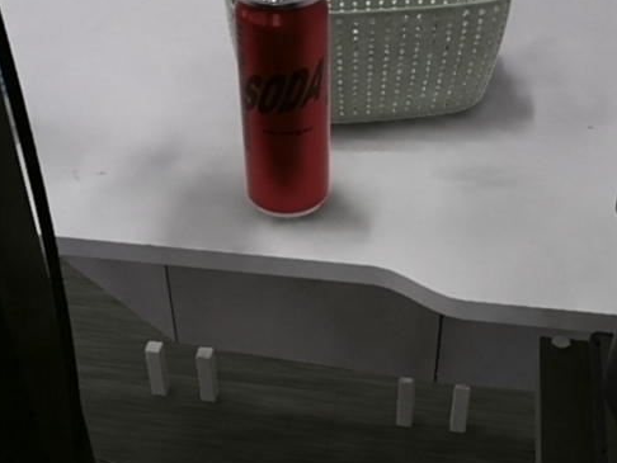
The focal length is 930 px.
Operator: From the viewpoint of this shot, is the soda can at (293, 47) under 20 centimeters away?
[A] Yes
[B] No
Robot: [B] No
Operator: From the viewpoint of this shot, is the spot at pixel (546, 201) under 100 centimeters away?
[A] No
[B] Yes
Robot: [B] Yes
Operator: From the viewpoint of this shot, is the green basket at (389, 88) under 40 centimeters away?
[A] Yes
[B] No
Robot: [B] No
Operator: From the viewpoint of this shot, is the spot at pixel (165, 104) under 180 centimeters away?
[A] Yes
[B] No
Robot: [A] Yes
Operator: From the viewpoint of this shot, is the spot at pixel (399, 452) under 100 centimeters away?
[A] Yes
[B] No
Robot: [B] No
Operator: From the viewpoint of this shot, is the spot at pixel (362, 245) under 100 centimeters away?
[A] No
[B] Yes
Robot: [B] Yes
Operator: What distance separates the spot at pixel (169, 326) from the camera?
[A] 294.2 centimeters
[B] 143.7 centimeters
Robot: [B] 143.7 centimeters
